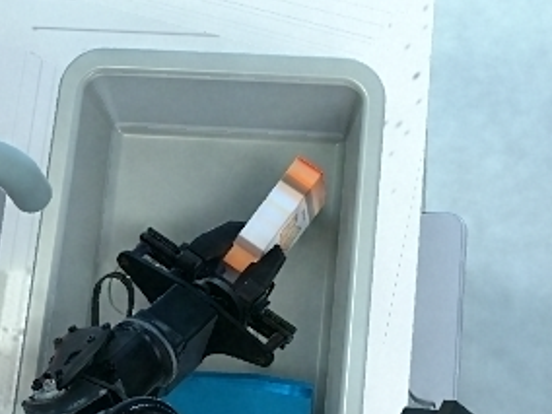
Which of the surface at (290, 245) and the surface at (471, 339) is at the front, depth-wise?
The surface at (290, 245) is nearer.

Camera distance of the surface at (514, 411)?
Roughly 140.7 centimetres from the viewpoint.

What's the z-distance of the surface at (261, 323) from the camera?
The camera is 81.9 centimetres from the surface at (261, 323).

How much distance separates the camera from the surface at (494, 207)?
About 147.1 centimetres.

